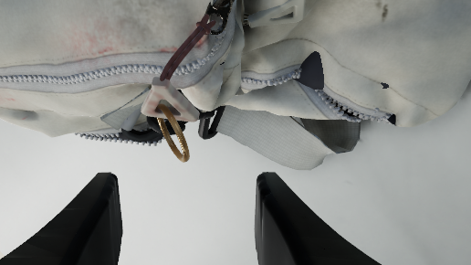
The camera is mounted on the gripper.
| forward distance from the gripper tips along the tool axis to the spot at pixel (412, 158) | 11 cm |
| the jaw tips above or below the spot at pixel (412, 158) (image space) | below |
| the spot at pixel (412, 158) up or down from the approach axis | down |
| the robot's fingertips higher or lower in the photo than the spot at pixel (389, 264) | higher |
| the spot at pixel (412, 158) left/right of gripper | right |
